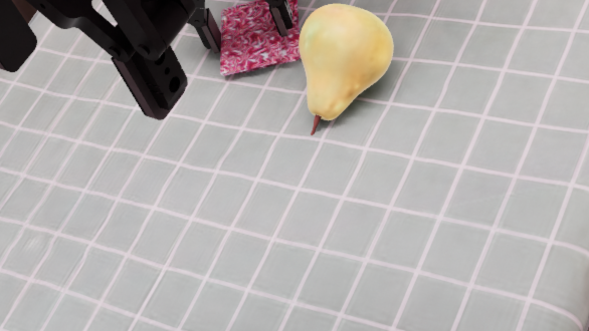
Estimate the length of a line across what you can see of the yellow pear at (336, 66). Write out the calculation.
Real span ≈ 6.7 cm
Edge pixels: (305, 71), (391, 59)
Apparent span = sqrt((391 - 305)^2 + (71 - 59)^2) = 87 px
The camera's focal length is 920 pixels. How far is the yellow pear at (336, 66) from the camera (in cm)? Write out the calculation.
Distance = focal length * real span / apparent span = 920 * 6.7 / 87 = 70.9 cm
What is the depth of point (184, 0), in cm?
32.4
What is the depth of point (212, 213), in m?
0.74
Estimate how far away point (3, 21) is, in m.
0.41
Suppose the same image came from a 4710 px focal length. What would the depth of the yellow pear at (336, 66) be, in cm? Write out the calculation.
Distance = focal length * real span / apparent span = 4710 * 6.7 / 87 = 362.7 cm
